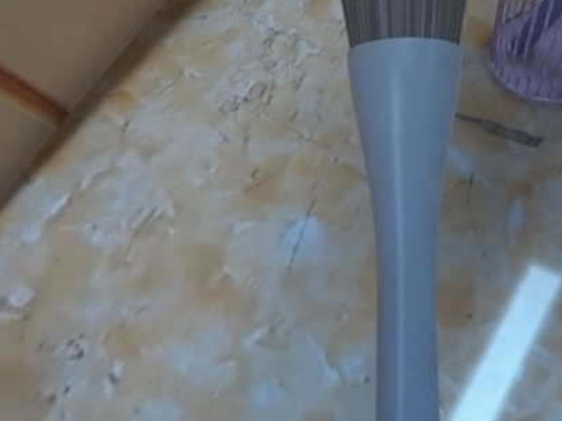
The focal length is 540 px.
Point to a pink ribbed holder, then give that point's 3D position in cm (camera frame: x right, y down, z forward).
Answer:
(561,73), at (17.1, -8.4, 31.4)

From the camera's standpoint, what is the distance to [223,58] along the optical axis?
1.241ft

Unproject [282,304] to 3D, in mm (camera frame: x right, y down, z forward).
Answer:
(1, 50, 285)

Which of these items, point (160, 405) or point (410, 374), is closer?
point (410, 374)

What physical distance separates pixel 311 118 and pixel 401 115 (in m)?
0.276

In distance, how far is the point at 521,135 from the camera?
0.303 m

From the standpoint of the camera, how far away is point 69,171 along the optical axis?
1.173ft

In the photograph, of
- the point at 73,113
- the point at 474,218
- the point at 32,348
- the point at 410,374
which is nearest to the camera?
the point at 410,374

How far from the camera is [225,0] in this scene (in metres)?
0.404

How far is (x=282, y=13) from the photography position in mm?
388

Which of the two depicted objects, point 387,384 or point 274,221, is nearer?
point 387,384

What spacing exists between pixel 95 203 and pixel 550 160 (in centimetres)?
26.6

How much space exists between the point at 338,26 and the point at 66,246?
8.62 inches

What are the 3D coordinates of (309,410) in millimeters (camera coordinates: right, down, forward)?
(14, 97, 256)

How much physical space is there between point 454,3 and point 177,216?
27.2 centimetres

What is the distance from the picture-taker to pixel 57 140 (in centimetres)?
37.2

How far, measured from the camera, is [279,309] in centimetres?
28.4

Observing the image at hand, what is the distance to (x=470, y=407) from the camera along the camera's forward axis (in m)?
0.239
